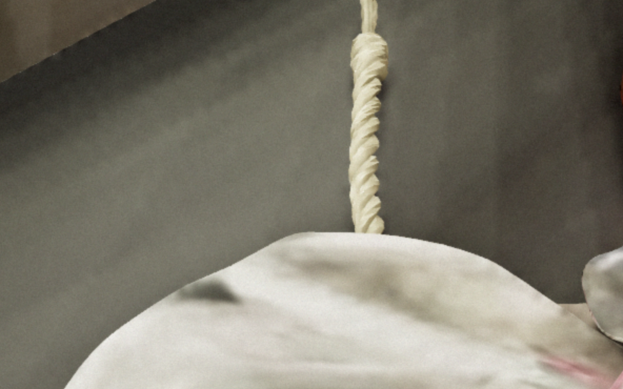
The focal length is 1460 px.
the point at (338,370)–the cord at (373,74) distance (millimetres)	195
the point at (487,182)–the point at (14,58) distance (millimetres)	445
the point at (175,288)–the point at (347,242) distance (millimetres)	72
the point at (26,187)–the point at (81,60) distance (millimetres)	80
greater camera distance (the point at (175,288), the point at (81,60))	point at (81,60)
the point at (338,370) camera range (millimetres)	442
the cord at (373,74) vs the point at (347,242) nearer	point at (347,242)
